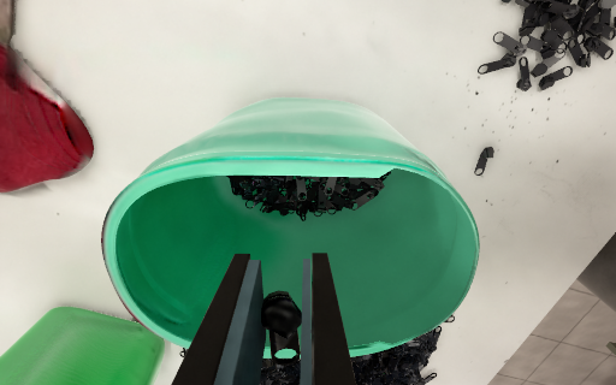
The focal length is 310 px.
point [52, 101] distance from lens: 289 mm
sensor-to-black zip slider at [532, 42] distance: 278 mm
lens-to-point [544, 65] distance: 282 mm
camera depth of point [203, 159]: 128 mm
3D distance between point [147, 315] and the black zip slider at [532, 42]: 361 mm
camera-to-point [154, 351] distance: 397 mm
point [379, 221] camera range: 283 mm
